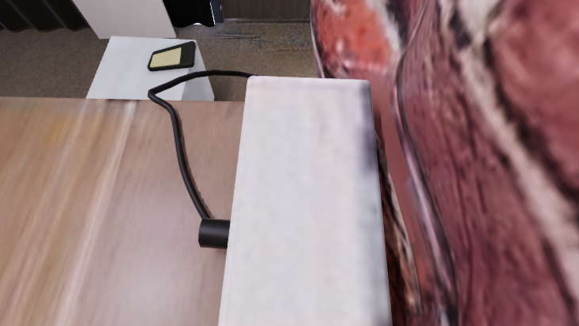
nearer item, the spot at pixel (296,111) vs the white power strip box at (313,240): the white power strip box at (313,240)
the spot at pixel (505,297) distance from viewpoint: 9 cm
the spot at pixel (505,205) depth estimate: 9 cm
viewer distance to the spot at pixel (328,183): 14 cm
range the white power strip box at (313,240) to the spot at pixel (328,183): 3 cm
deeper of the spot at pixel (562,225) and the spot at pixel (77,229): the spot at pixel (77,229)
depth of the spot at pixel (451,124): 11 cm
